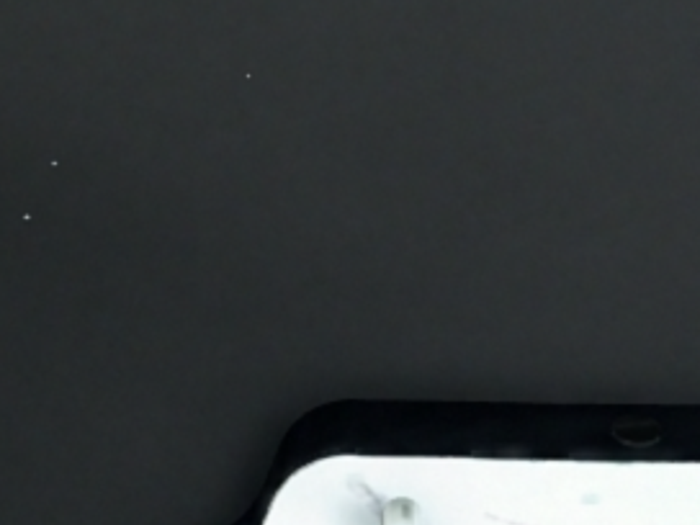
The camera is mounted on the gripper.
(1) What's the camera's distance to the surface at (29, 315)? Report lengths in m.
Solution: That's 0.281 m.
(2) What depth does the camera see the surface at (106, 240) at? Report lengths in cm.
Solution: The depth is 27.2 cm.
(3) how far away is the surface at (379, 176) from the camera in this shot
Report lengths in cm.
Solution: Roughly 26.4 cm.
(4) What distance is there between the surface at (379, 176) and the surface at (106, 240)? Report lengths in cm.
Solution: Roughly 5.4 cm.
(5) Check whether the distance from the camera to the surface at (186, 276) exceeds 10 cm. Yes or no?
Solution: yes
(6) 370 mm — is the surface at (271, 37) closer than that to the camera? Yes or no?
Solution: yes
